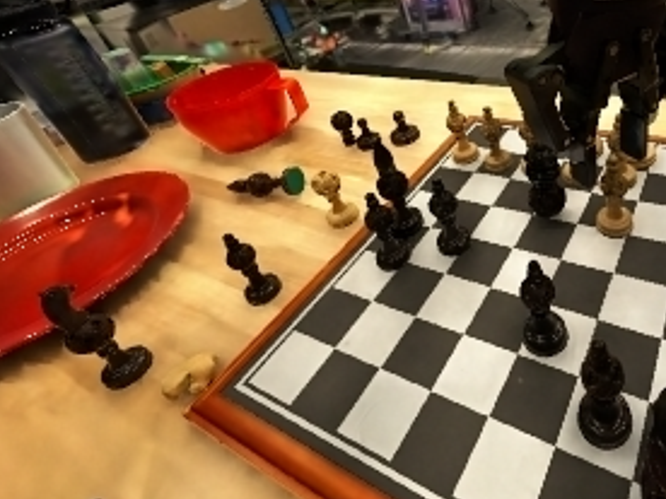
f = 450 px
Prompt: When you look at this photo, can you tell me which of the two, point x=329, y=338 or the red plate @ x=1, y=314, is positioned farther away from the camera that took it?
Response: red plate @ x=1, y=314

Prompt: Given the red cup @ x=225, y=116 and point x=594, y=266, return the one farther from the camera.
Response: red cup @ x=225, y=116

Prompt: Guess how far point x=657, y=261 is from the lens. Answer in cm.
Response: 27.1

